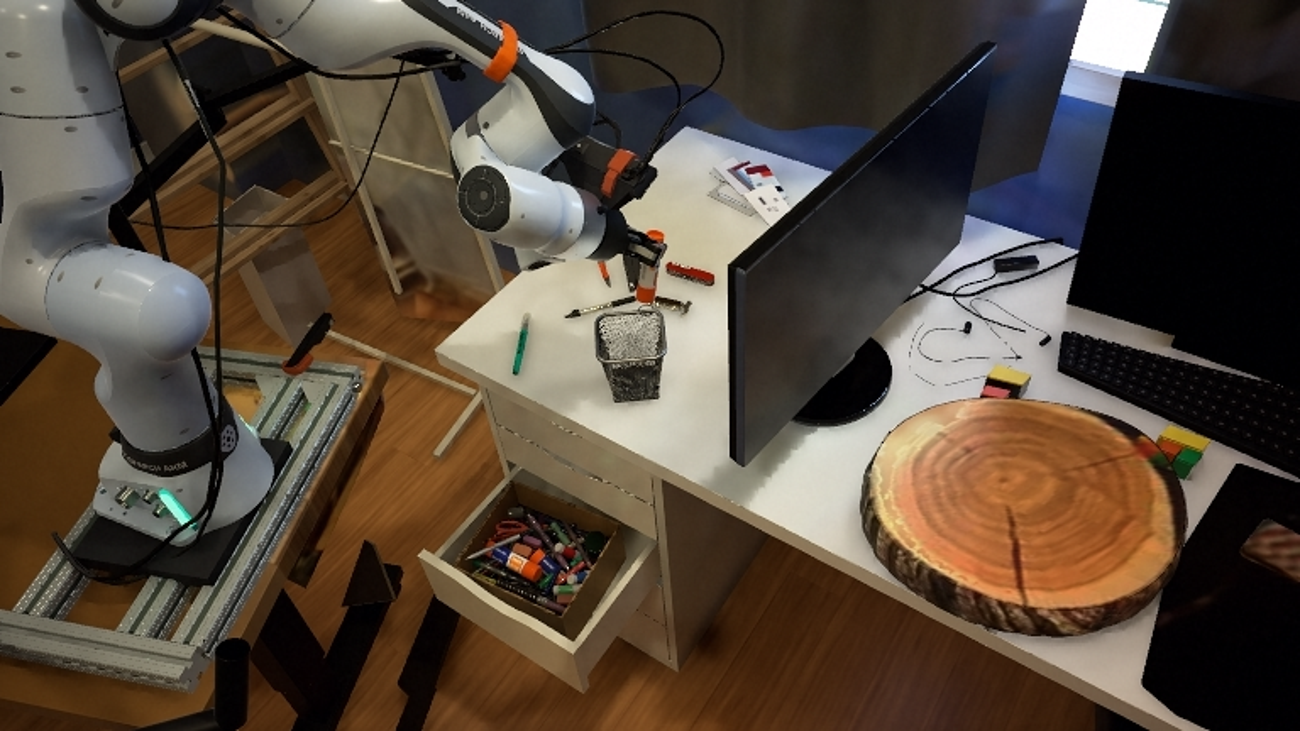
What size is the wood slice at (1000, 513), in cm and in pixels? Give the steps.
Actual span ≈ 38.3 cm
Edge pixels: (861, 495), (1184, 538)
Span in the image = √((1184 - 861)² + (538 - 495)²) = 326 px
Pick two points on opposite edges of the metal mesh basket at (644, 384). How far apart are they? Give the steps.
Actual span ≈ 9.7 cm
Edge pixels: (597, 359), (666, 352)
Span in the image = √((666 - 597)² + (359 - 352)²) = 69 px
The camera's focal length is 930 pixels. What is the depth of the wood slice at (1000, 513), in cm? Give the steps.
Distance from the camera = focal length · actual span / span in the image = 930 · 38.3 / 326 = 109.3 cm
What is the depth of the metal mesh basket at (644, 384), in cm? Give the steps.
Distance from the camera = focal length · actual span / span in the image = 930 · 9.7 / 69 = 130.7 cm
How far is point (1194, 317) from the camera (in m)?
1.352
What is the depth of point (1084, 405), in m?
1.347
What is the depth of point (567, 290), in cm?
158.5
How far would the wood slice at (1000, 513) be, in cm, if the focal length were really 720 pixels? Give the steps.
Distance from the camera = focal length · actual span / span in the image = 720 · 38.3 / 326 = 84.6 cm
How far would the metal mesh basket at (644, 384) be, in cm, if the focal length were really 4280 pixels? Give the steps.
Distance from the camera = focal length · actual span / span in the image = 4280 · 9.7 / 69 = 601.7 cm
